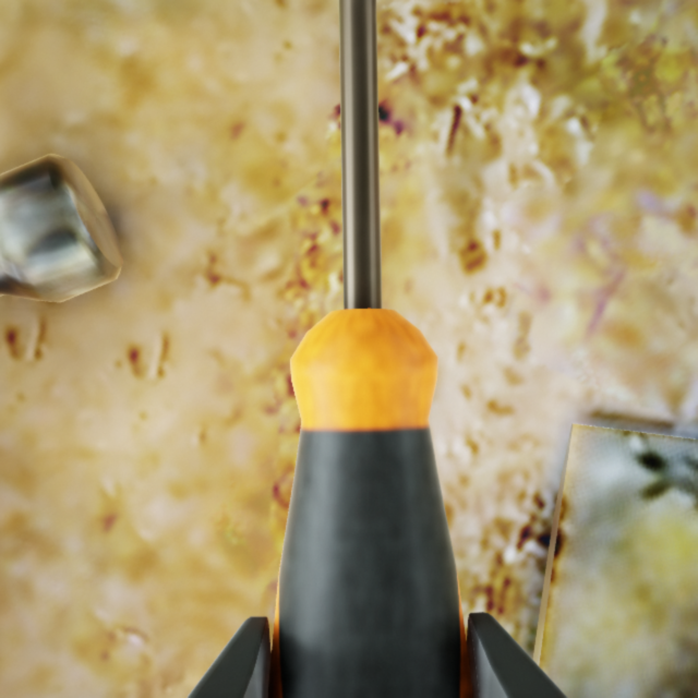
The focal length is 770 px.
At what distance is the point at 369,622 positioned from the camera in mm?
100

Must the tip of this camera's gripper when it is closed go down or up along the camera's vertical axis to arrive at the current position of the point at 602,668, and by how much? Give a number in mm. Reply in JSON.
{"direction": "down", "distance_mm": 26}

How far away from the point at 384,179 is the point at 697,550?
0.360 ft

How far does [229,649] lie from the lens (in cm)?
10.0

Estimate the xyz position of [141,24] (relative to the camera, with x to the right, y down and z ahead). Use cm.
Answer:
(-4.8, -7.6, 18.0)

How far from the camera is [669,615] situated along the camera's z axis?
172mm

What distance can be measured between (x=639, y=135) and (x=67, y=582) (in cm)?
16.9

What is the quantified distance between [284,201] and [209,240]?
2.0 centimetres

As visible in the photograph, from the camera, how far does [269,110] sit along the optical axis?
0.590 ft

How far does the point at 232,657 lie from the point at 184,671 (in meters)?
0.09

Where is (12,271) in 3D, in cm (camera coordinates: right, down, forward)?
(-6.7, -1.6, 15.4)

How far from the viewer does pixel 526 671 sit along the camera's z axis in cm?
9.2

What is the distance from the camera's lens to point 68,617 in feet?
0.59

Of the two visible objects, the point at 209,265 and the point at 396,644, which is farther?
the point at 209,265

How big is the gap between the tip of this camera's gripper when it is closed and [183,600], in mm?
78

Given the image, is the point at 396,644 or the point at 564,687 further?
the point at 564,687

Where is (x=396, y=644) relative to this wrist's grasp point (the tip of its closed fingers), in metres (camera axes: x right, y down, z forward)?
(0.003, -0.006, -0.015)

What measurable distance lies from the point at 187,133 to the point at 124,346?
0.169 feet

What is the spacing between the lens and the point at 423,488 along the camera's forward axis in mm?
106

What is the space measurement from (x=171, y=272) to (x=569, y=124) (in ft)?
0.32

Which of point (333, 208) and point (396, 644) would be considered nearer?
point (396, 644)

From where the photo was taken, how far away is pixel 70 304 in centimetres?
18.0

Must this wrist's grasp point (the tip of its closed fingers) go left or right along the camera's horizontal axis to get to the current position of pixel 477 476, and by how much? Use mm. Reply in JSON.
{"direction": "right", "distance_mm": 27}

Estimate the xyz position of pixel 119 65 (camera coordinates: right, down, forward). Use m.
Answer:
(-0.054, -0.066, 0.180)

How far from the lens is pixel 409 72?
180 mm
